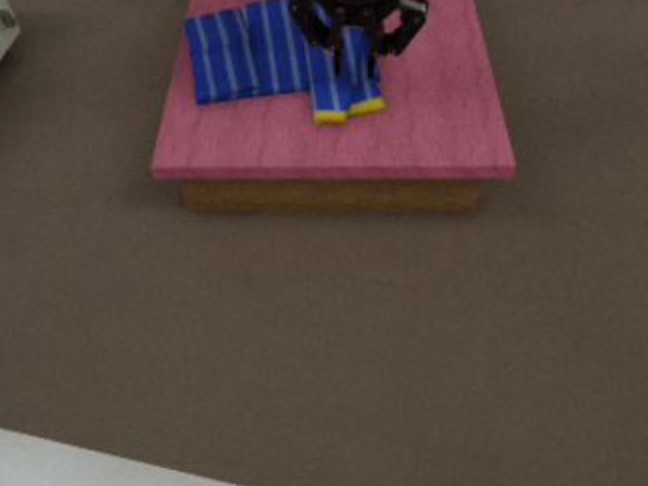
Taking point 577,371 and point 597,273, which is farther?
point 597,273

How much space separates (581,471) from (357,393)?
0.20 meters

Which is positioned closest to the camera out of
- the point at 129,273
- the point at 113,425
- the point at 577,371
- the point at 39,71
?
the point at 113,425

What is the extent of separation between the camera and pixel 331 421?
620 millimetres

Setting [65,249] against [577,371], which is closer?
[577,371]

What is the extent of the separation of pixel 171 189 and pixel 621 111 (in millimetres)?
590

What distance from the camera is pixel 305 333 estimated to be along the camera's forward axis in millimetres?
671

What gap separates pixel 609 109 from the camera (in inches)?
33.49

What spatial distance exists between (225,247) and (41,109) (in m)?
0.39

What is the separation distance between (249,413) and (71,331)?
220 mm

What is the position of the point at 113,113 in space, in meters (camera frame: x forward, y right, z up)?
(0.855, -0.310, 0.188)

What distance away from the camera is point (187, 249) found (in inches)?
28.63

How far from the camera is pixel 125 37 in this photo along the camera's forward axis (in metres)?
0.95

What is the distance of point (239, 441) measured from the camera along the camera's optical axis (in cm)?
60.5

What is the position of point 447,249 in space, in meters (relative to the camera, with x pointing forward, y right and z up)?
(0.730, 0.133, -0.004)

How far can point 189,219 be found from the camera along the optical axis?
751 millimetres

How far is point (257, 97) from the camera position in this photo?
713 millimetres
